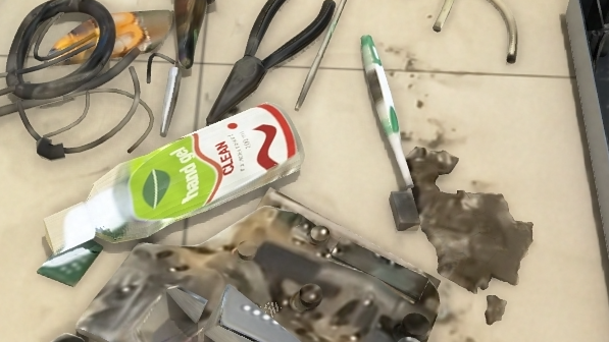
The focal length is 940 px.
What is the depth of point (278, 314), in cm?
60.0
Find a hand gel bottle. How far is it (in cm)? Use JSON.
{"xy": [161, 202], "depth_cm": 63.9}
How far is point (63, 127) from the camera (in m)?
0.714
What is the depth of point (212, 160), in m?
0.652
